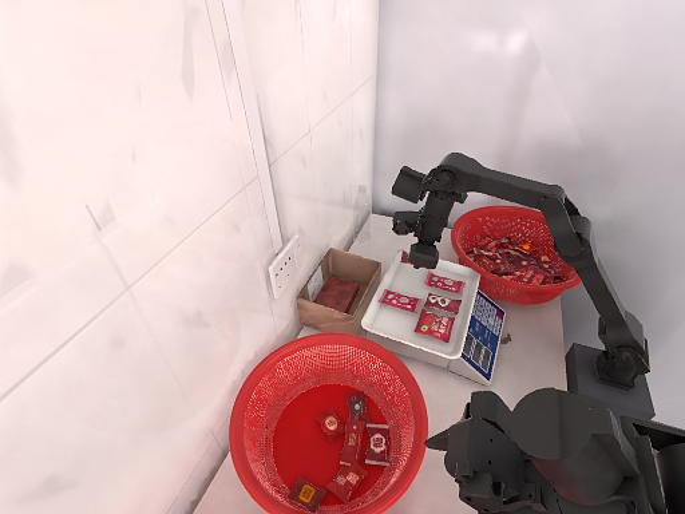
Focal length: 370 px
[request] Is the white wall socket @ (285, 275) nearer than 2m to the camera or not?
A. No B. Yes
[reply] B.
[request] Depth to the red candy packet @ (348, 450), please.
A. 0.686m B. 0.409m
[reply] A.
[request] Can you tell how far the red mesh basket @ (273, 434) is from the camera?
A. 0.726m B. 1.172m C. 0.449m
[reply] A.
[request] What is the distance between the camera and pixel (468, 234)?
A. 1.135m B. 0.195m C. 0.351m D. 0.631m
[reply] A.
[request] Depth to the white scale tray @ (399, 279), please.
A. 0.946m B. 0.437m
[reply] A.
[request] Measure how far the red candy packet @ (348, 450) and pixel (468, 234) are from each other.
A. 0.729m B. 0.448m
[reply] A.
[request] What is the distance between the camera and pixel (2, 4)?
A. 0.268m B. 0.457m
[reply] A.
